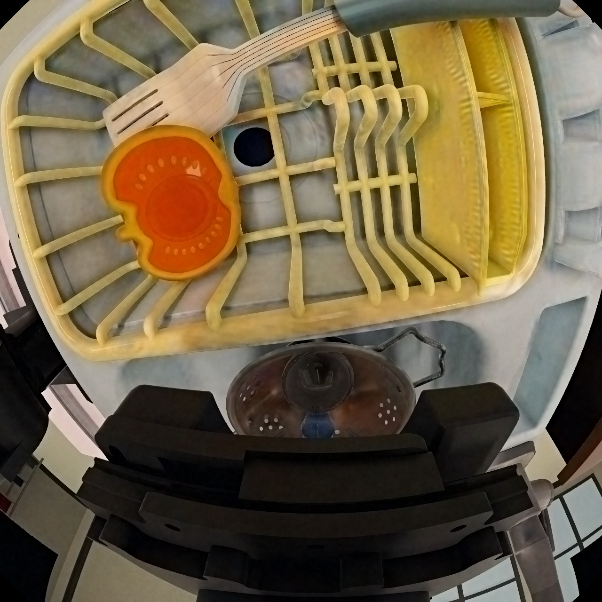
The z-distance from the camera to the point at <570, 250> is 63 millimeters.
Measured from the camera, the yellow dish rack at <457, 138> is 63 millimeters away.
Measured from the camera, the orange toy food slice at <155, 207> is 82 millimeters away.
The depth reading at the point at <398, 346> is 162 millimeters.
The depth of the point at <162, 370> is 149 millimeters.
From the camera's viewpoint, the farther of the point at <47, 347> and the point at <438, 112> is the point at <47, 347>.
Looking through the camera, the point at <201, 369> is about 177 millimeters away.
